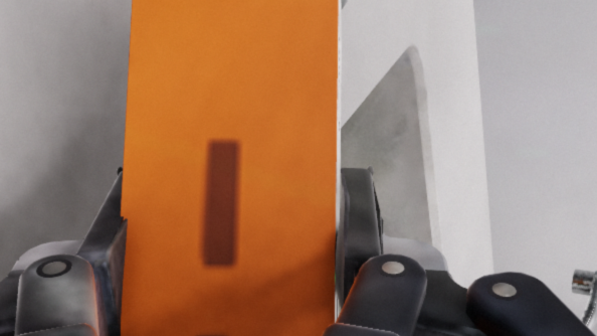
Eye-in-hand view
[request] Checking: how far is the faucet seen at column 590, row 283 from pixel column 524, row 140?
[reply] 50.2 centimetres
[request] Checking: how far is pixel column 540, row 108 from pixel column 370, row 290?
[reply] 107.8 centimetres
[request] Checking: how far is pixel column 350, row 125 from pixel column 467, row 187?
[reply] 20.4 centimetres
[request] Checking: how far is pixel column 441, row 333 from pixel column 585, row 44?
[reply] 112.1 centimetres
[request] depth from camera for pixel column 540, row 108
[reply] 113.4 centimetres
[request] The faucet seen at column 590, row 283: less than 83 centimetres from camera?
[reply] yes
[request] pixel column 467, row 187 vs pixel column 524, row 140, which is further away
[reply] pixel column 524, row 140
